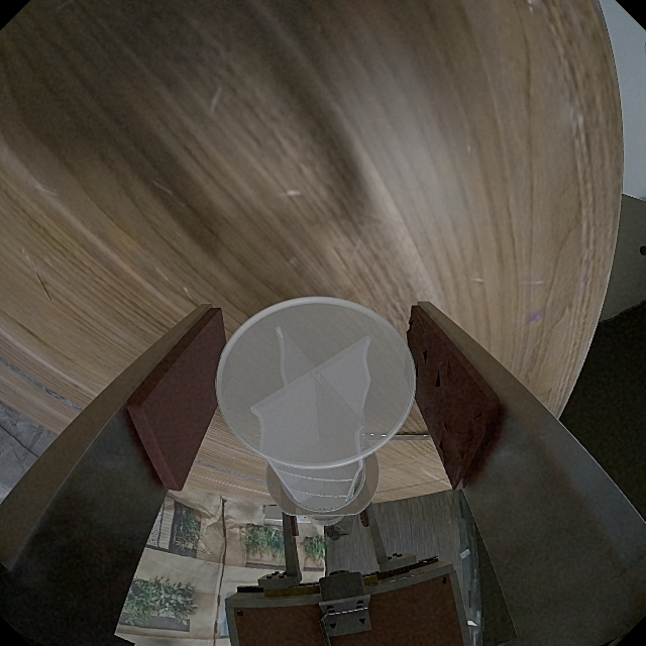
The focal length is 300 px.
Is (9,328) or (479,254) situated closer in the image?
(479,254)

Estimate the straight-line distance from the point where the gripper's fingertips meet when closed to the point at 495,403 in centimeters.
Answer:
5.1

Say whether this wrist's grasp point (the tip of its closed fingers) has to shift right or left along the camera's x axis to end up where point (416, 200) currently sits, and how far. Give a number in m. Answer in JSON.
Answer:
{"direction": "right", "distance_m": 0.035}

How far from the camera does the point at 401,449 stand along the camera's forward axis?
12.38 inches

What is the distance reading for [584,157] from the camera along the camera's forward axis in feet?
0.236

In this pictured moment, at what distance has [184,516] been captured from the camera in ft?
1.717

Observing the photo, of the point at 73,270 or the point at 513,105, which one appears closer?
the point at 513,105

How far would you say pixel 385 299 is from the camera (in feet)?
0.435

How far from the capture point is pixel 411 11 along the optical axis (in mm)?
47

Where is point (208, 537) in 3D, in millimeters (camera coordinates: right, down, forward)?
(-268, 502, 541)

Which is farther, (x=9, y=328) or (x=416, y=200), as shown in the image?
(x=9, y=328)

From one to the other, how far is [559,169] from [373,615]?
0.818 feet

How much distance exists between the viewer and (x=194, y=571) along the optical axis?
46.3cm

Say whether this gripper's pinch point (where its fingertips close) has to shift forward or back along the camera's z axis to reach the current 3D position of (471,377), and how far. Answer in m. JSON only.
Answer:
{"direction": "back", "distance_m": 0.037}

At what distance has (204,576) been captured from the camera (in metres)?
0.470

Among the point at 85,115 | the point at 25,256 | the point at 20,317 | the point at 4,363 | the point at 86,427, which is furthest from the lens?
the point at 4,363

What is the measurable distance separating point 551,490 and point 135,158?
0.129m

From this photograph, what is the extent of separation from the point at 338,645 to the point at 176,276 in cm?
23.0

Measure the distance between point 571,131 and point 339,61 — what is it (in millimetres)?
86

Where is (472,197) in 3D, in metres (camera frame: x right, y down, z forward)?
(0.054, -0.045, 0.093)

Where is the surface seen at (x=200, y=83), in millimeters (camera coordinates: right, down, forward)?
(-36, -70, 63)

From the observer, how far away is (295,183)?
91 millimetres

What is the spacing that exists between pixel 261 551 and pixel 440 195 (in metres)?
0.891

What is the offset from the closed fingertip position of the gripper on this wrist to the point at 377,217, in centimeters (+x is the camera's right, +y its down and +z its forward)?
(2.1, -4.3, 2.1)

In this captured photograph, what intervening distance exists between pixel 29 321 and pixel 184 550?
0.611 m

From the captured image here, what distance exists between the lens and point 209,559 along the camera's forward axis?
1.661 ft

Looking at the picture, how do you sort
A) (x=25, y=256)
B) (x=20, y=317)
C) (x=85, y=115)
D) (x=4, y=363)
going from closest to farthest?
(x=85, y=115) → (x=25, y=256) → (x=20, y=317) → (x=4, y=363)
